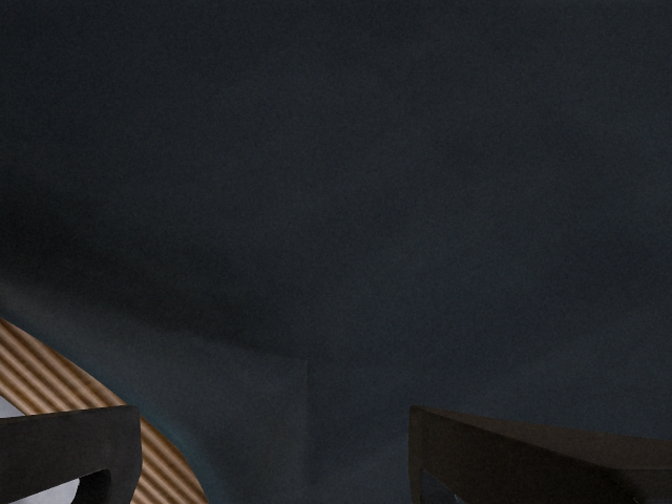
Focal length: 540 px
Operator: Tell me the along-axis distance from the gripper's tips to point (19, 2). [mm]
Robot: 23 mm more.
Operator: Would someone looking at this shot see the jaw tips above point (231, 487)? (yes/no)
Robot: Yes.
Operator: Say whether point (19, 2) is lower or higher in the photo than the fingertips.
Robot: In the photo, point (19, 2) appears higher than the fingertips.
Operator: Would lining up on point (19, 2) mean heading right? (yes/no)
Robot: no
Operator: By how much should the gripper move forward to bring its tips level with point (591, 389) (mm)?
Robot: 44 mm forward.
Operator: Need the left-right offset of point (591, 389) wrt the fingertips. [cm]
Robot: About 8.5 cm right, I think.
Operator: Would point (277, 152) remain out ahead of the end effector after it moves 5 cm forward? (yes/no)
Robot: no
